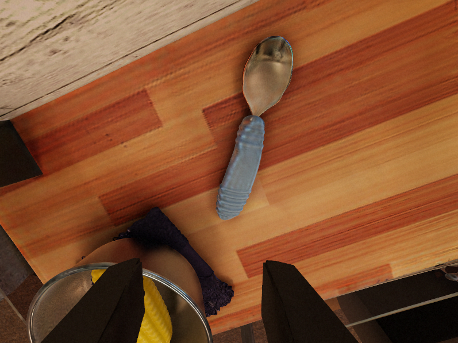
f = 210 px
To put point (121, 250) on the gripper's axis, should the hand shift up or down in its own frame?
The gripper should go down.

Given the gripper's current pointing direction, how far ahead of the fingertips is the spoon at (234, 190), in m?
About 0.073m along the axis.

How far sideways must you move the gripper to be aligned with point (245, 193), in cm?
It comes to 2.7cm to the right.

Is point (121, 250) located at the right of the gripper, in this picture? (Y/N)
N

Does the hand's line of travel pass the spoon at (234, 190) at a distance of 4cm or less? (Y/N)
Y

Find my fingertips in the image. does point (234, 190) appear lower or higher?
Point (234, 190) is higher in the image.

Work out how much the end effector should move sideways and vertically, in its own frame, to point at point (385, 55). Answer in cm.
Move the gripper 11.8cm to the right and 9.7cm up.

